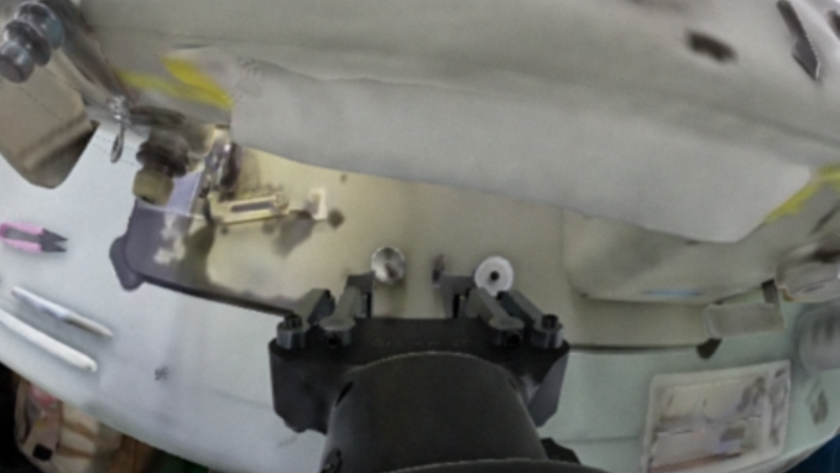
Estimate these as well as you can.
Suppose you drive the end effector forward by 7 centimetres. Would you still come up short of the spot at (123, 229)? (Y/N) N
Do you need to move left to be aligned with the pink handled thread snips? (Y/N) Y
The spot at (123, 229) — how much sideways and how much up or down to line up (cm)? A rough figure will do. left by 22 centimetres; up by 1 centimetre
what in-plane offset gets the end effector aligned with the spot at (318, 182) in the wrist cam view
Use cm. A rough figure will do. left by 6 centimetres; up by 5 centimetres
